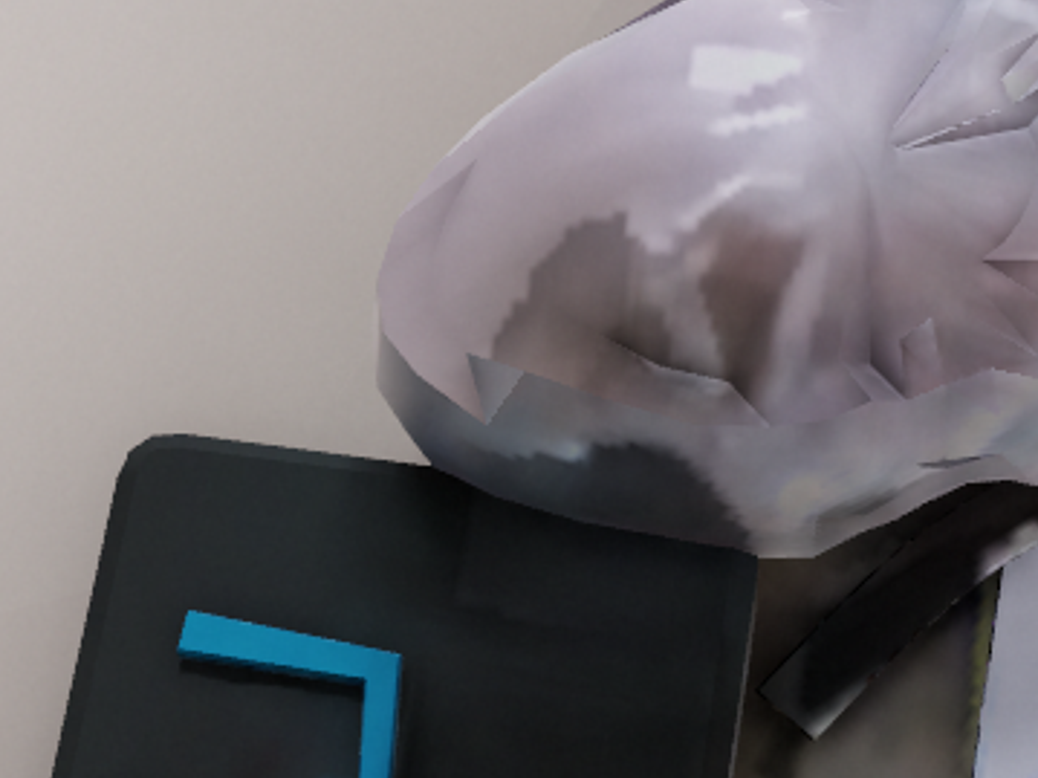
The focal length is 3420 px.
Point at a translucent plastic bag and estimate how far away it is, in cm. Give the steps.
Pixel: (654, 218)
Edges: (645, 11), (951, 489)
Apparent size = √((951 - 645)² + (489 - 11)²) = 568 px
True size ≈ 13.1 cm
Depth = focal length · true size / apparent size = 3420 · 13.1 / 568 = 78.9 cm
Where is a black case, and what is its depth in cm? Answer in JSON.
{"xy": [305, 764], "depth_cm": 78.8}
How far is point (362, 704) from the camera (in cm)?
79.3
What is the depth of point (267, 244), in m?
0.894
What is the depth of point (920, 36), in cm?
79.3
